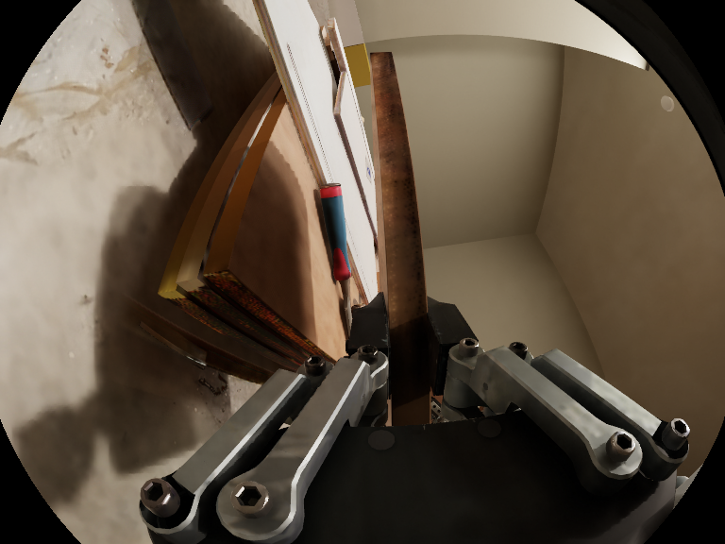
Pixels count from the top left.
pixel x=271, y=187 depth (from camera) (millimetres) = 214
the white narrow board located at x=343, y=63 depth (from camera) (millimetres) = 544
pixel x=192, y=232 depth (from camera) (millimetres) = 166
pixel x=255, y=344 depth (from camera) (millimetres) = 232
